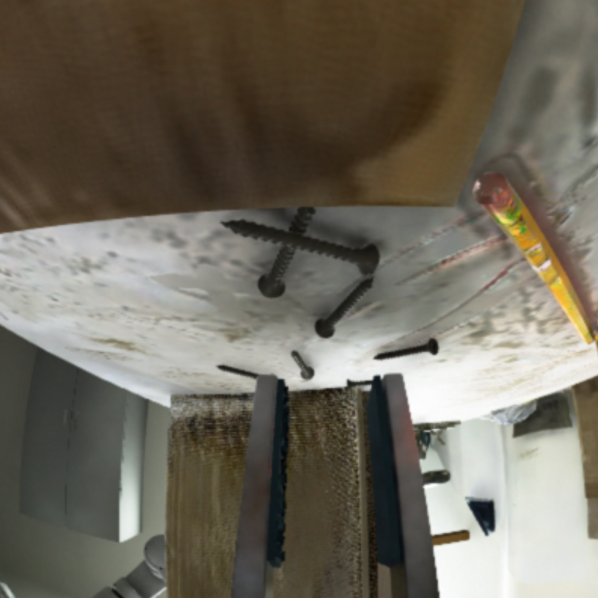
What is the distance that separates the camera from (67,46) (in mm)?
24

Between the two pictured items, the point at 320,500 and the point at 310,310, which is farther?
the point at 320,500

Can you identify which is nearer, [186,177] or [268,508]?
[186,177]

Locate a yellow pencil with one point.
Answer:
(485, 189)

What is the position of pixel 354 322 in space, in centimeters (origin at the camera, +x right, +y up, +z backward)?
(2.1, -0.9, -14.0)

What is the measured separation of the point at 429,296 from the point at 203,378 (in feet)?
0.59

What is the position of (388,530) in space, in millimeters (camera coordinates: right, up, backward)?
(21, -55, -73)

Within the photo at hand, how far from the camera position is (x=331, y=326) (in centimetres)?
12.8

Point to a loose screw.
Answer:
[323,325]

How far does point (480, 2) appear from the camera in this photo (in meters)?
0.02

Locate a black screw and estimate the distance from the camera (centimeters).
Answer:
(360, 257), 8.4 centimeters

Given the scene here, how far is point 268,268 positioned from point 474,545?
39.79 inches

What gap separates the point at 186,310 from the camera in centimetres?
13.1

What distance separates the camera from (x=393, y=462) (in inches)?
3.40

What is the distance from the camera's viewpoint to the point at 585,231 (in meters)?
0.08

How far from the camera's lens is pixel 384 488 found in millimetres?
82

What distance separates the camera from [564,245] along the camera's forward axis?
0.09m

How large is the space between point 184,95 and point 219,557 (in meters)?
0.32

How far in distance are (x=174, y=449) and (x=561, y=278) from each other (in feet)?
1.04

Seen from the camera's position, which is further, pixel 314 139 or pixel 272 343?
pixel 272 343
